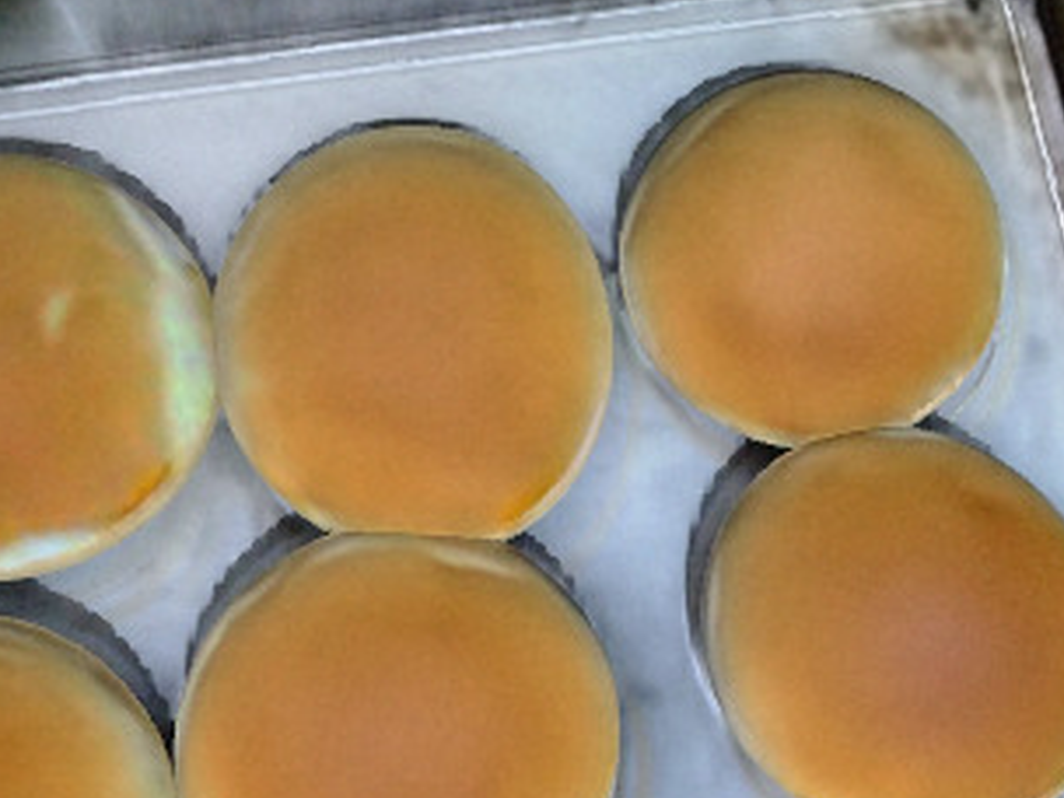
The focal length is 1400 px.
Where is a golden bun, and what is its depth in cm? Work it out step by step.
Location: (803, 187)
Edges: (623, 288), (1000, 219)
Apparent size = √((1000 − 623)² + (288 − 219)²) = 383 px
Physical size ≈ 10.6 cm
Depth = focal length × physical size ÷ apparent size = 1400 × 10.6 ÷ 383 = 38.7 cm
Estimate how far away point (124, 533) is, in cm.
34.6
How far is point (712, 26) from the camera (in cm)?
41.8
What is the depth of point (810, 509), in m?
0.358
